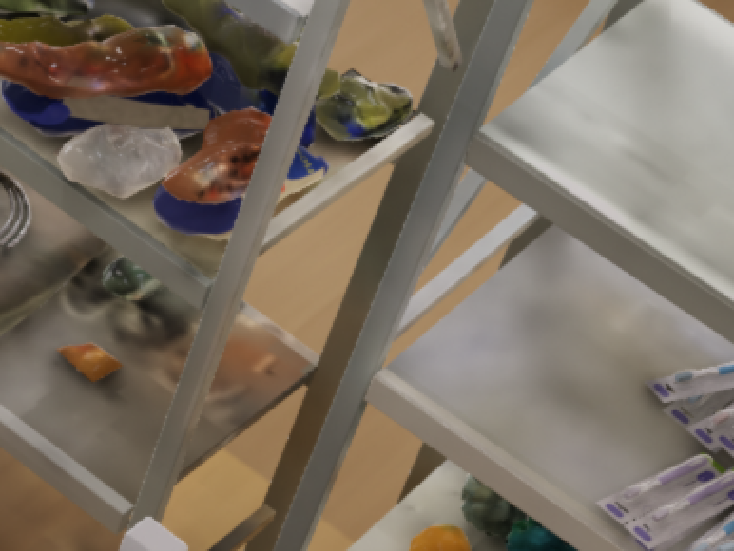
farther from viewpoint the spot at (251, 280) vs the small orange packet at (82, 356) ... the spot at (251, 280)
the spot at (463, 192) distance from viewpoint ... 4.12 m
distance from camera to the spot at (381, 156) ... 4.45 m
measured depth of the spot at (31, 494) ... 5.21 m
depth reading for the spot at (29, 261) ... 4.85 m
